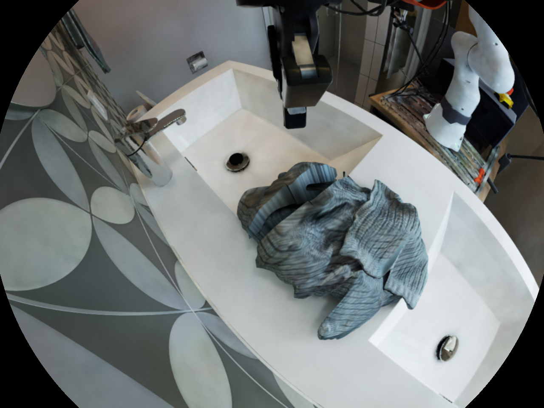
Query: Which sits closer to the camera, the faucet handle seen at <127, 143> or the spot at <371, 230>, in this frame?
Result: spot at <371, 230>
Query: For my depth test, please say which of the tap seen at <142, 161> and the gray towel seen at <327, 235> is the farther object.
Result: tap
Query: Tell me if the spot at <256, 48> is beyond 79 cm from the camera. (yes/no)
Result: Yes.
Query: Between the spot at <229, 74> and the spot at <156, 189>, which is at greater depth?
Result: spot at <229, 74>
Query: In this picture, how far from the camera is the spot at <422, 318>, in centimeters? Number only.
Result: 28.4
